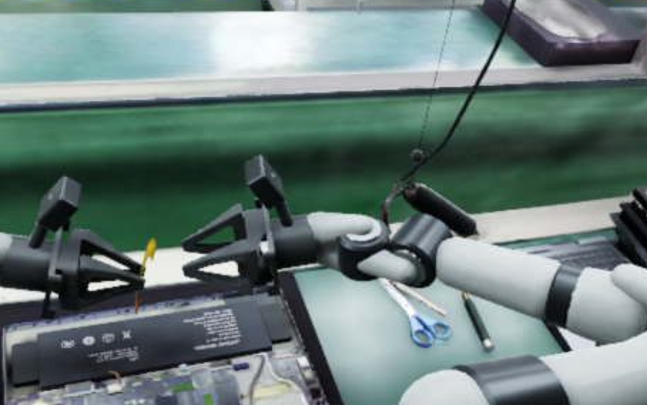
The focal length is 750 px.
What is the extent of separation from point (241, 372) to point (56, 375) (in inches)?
8.55

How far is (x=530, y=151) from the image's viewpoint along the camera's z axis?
4.850 feet

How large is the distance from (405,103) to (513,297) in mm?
889

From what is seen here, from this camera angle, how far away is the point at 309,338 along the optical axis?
39.08 inches

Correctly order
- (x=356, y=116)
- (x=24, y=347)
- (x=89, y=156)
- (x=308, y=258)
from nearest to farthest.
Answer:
(x=308, y=258)
(x=24, y=347)
(x=89, y=156)
(x=356, y=116)

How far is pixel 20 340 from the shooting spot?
91.9cm

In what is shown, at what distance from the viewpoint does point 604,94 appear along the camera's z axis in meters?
1.716

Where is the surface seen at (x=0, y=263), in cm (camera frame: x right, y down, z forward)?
(-33.3, 6.3, 77.0)

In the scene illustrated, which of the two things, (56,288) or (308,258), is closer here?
(56,288)

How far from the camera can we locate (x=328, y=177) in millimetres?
1327

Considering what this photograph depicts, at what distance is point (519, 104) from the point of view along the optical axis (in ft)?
5.343

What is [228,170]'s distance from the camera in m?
1.308

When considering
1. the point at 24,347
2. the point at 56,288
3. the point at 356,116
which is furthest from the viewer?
the point at 356,116

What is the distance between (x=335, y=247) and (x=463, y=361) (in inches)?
11.33

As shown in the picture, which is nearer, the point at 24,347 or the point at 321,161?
the point at 24,347

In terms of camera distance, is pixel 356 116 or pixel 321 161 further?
pixel 356 116

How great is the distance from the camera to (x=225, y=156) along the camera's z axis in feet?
4.403

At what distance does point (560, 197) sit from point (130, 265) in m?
0.838

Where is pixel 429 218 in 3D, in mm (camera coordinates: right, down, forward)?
(114, 18, 808)

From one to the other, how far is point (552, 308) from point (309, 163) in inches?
27.76

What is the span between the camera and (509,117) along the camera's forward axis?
1578 mm

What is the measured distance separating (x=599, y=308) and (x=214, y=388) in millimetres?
448

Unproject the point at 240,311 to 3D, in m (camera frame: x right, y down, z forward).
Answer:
(-0.110, 0.144, 0.988)
